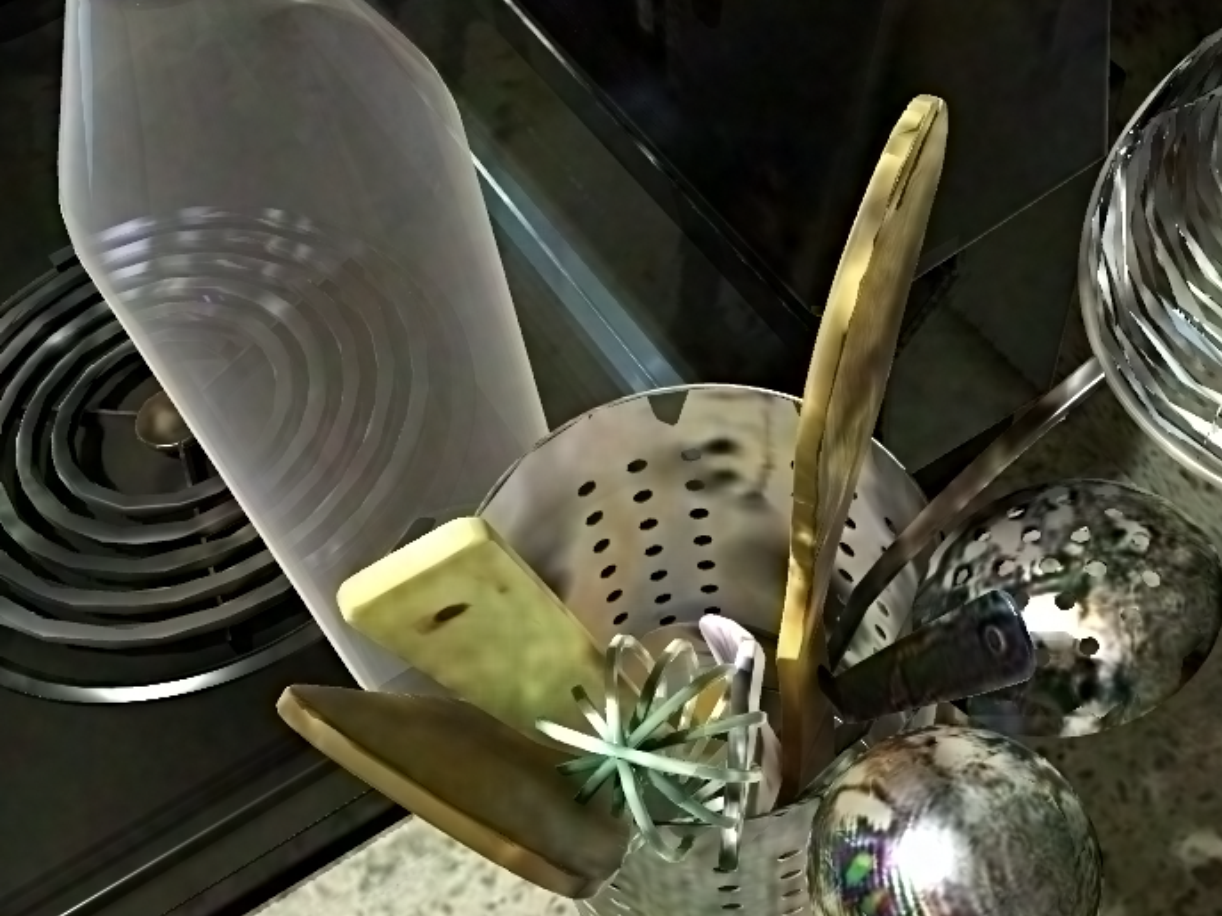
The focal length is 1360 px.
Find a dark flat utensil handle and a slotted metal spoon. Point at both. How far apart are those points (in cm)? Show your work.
Dark flat utensil handle: at (936, 650), depth ≈ 27.7 cm
Slotted metal spoon: at (1160, 644), depth ≈ 27.7 cm
Gap in the image plane ≈ 4.5 cm
Depth gap = 27.7 - 27.7 = 0.0 cm
Total distance = √(gap in the image plane² + depth gap²) = √(4.5² + 0.0²) = 4.5 cm
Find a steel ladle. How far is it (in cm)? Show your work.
Pixel: (979, 913)
Opposite edges: (813, 913), (1095, 833)
Size in the image = √((1095 - 813)² + (913 - 833)²) = 293 px
Actual size ≈ 5.8 cm
Distance = focal length · actual size / size in the image = 1360 · 5.8 / 293 = 26.9 cm
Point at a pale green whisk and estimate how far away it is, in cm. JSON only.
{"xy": [659, 787], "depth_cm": 25.0}
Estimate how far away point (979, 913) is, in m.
0.25
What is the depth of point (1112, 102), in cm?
38.0
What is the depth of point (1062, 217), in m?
0.41
